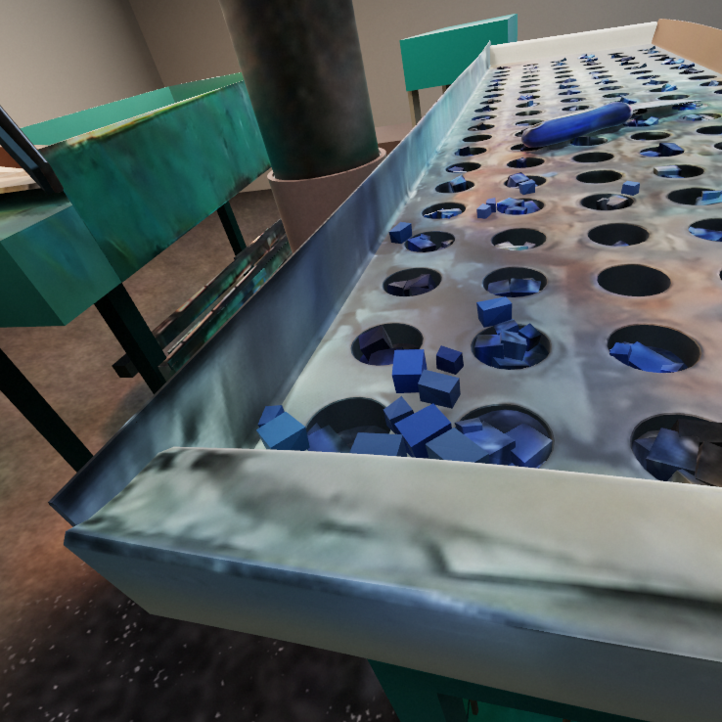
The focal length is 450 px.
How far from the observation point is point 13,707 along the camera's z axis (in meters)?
0.966

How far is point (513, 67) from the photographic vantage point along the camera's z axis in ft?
3.173

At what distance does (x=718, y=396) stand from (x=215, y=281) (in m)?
0.944

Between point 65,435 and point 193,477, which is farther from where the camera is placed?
point 65,435

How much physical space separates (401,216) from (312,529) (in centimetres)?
29.0

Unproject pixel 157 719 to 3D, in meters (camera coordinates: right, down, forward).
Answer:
(-0.383, 0.685, 0.874)

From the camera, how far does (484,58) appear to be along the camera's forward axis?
3.067 feet

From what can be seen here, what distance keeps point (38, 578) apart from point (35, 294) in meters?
1.045

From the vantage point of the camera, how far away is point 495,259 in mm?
257

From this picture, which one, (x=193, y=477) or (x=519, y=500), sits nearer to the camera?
(x=519, y=500)

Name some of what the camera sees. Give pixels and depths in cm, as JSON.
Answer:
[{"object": "small blue block", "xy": [429, 386], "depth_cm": 16.5}, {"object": "blue handled scraper", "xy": [608, 114], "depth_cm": 42.6}]

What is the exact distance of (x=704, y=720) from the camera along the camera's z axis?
0.248ft

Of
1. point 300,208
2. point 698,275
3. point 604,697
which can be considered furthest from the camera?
point 300,208

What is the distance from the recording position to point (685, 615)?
0.066m

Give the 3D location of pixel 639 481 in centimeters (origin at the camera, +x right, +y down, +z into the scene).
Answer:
(6.1, 2.7, 9.1)

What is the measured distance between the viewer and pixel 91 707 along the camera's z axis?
925 mm

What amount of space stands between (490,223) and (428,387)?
183mm

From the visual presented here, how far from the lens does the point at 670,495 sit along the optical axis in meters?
0.087
